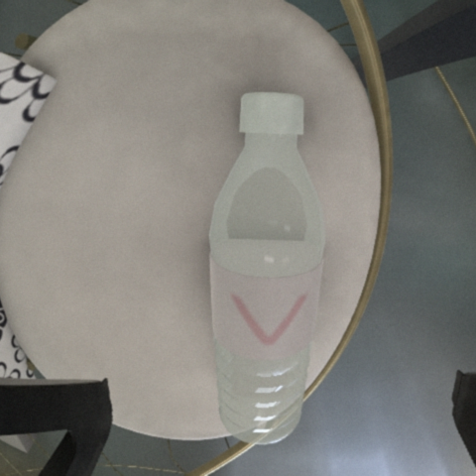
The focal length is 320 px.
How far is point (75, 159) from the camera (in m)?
0.188
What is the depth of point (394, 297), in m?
0.786
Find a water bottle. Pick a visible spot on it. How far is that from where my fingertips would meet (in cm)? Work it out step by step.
Where the fingertips would meet: at (285, 415), depth ≈ 7.2 cm
Water bottle: at (258, 327), depth ≈ 16.6 cm
Ahead = object depth − fingertip depth = 16.6 − 7.2 = 9.4 cm
Right of the fingertips ≈ -0.8 cm
Down from the fingertips ≈ 0.3 cm
Distance = √(ahead² + right² + down²) = √(9.4² + (-0.8)² + 0.3²) = 9.4 cm
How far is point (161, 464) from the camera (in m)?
1.081
